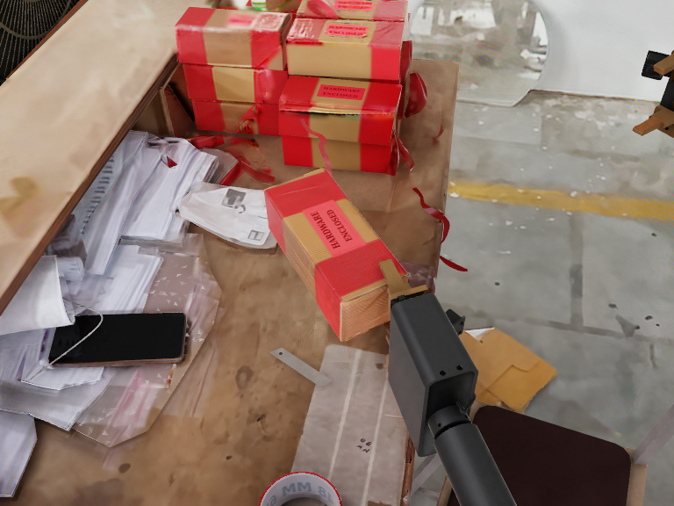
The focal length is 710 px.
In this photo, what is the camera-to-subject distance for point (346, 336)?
0.73m

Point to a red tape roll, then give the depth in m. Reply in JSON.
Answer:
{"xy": [310, 488], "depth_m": 0.794}

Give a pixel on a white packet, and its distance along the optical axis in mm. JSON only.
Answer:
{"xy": [228, 221], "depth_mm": 1107}

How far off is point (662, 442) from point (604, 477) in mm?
106

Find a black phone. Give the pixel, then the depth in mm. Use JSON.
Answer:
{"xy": [151, 333], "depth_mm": 953}

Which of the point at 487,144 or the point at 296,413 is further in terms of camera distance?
the point at 487,144

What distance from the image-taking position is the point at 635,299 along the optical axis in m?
2.02

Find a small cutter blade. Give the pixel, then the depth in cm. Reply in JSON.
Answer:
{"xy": [291, 362], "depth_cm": 94.3}

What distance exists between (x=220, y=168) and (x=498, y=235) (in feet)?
4.01

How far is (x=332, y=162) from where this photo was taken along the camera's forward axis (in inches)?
48.15

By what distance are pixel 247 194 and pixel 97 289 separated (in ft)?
0.94

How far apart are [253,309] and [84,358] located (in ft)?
0.77

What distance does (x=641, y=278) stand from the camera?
2.08 meters

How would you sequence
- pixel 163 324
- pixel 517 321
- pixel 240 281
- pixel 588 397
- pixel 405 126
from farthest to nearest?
1. pixel 517 321
2. pixel 588 397
3. pixel 405 126
4. pixel 240 281
5. pixel 163 324

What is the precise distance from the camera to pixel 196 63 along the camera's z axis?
1233mm

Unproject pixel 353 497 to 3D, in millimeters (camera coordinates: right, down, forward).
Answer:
(19, 280, 809)

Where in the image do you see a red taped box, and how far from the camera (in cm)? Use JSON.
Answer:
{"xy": [302, 222], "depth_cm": 75.6}

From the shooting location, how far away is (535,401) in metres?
1.79

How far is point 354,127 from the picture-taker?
45.45 inches

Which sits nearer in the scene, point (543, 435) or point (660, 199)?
point (543, 435)

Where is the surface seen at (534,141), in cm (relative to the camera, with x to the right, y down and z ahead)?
(71.6, -40.2, 255.8)

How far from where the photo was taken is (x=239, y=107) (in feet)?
4.19
